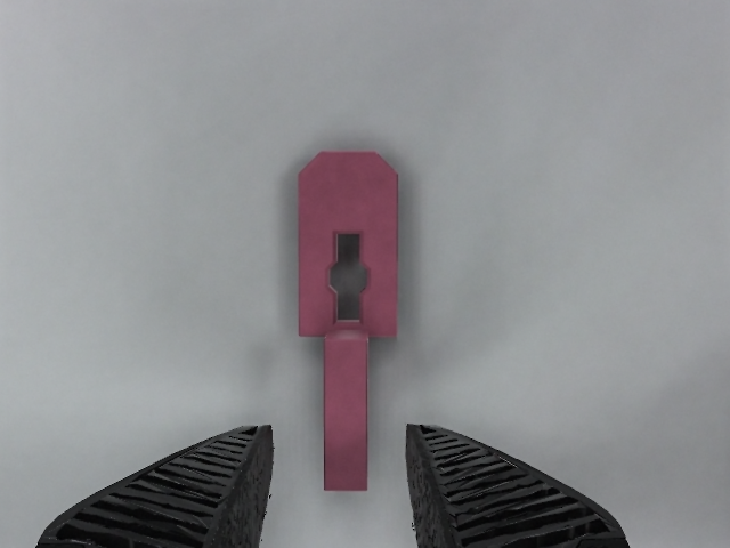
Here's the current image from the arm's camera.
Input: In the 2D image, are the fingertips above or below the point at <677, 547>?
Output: Above.
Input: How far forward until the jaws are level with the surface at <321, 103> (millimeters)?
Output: 37 mm.
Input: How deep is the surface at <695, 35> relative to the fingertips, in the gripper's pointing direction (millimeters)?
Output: 41 mm.
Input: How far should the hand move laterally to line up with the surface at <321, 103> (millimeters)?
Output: Left by 5 mm.
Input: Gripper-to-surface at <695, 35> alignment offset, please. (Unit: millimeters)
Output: Right by 79 mm, up by 80 mm.
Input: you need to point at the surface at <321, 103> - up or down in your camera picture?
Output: Up.
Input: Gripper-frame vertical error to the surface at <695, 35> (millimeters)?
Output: Up by 80 mm.
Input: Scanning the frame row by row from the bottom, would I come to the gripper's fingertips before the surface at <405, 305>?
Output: Yes.
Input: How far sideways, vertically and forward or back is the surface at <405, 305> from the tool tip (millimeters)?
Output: Right by 15 mm, up by 21 mm, forward by 25 mm.
